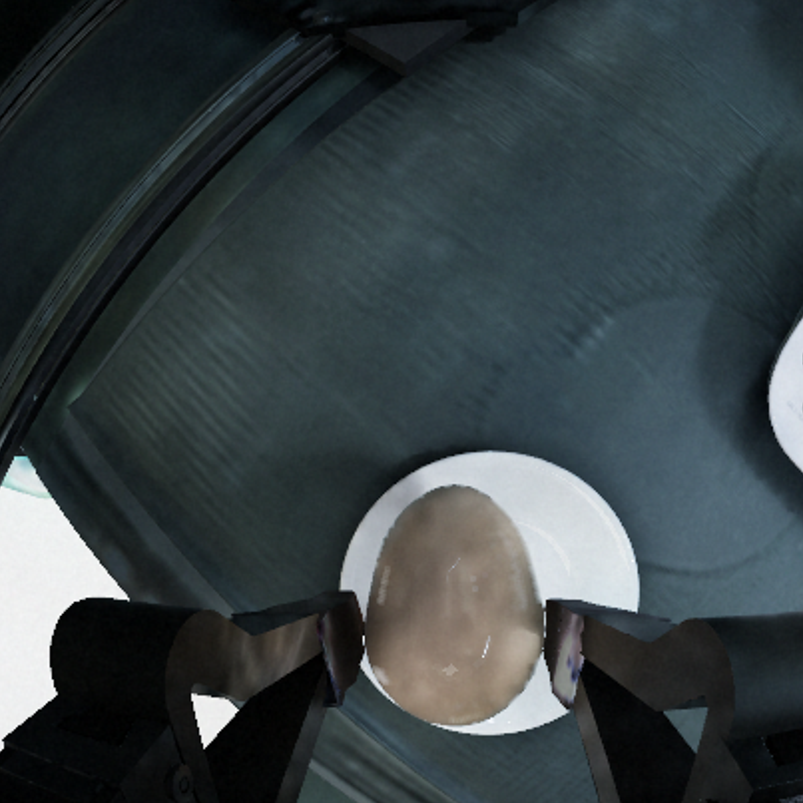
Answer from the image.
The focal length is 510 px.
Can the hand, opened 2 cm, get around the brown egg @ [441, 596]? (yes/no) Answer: no
